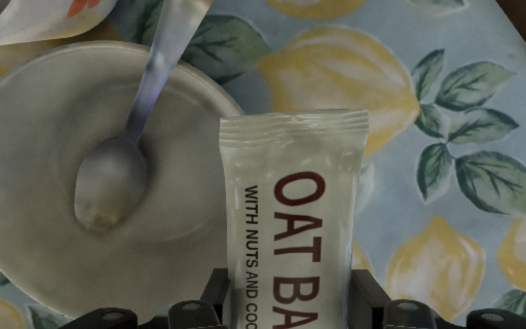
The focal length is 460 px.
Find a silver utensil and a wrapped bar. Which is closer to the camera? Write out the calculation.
Silver utensil: pixel (116, 189), depth: about 26.8 cm
Wrapped bar: pixel (284, 284), depth: about 14.2 cm
Depths: 14.2 < 26.8
Closer: wrapped bar
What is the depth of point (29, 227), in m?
0.245
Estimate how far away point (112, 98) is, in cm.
25.3
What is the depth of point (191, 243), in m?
0.274
